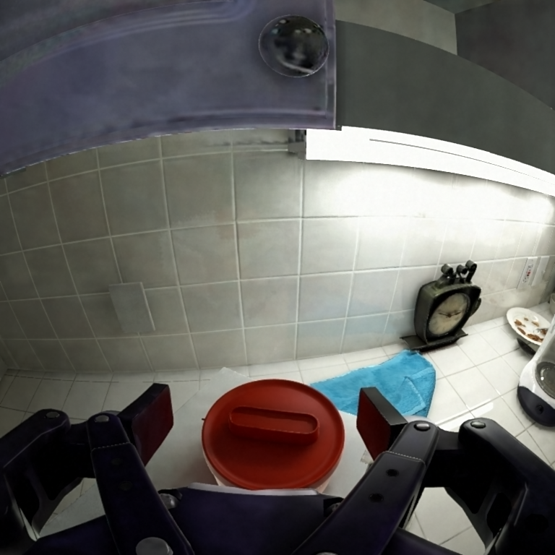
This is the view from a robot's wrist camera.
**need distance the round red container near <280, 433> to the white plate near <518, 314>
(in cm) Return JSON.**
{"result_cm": 96.6}

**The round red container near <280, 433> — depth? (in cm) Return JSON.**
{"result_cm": 19.6}

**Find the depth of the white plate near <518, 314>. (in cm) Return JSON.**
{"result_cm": 70.9}

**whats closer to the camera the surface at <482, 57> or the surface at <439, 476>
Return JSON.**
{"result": "surface at <439, 476>"}

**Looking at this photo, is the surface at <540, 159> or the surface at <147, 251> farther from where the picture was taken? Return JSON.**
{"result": "surface at <147, 251>"}

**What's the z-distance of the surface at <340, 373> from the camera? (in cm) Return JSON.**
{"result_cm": 59.6}

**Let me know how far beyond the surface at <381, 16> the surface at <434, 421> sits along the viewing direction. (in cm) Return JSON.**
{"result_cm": 15.3}

